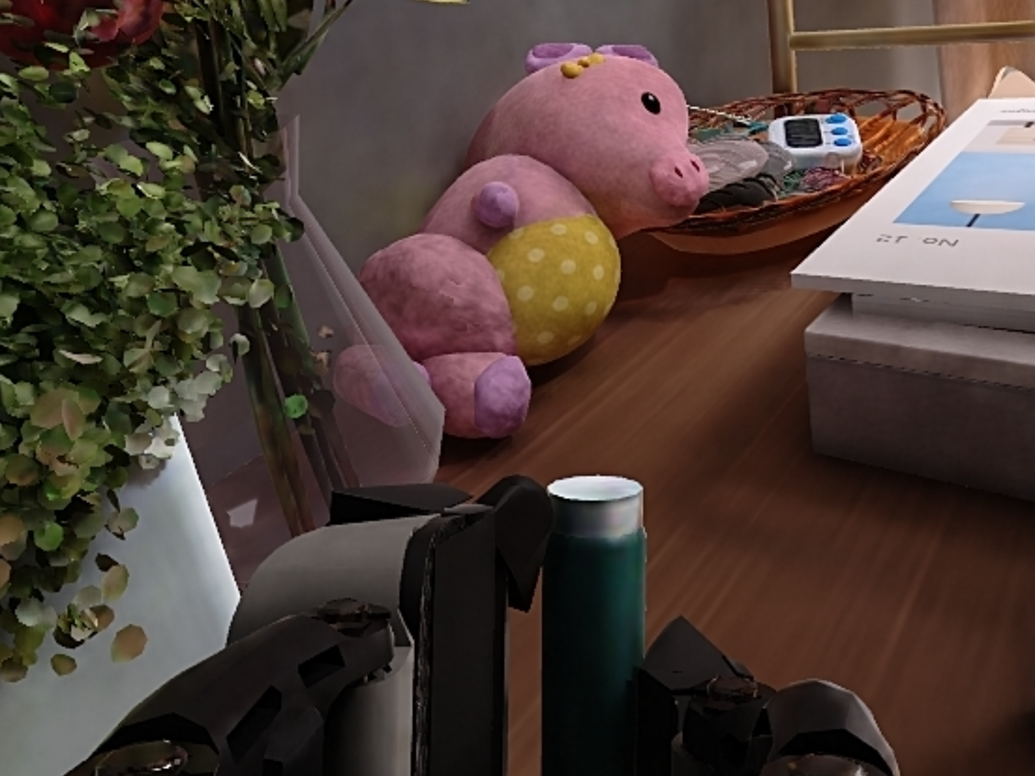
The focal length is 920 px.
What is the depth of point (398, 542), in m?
0.104
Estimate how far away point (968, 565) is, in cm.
27.6
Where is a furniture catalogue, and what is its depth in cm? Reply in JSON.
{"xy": [1017, 212], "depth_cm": 36.5}
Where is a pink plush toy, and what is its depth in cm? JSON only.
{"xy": [482, 261], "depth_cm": 38.6}
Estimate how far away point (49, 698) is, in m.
0.202
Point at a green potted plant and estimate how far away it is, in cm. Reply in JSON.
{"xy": [23, 688], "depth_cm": 19.7}
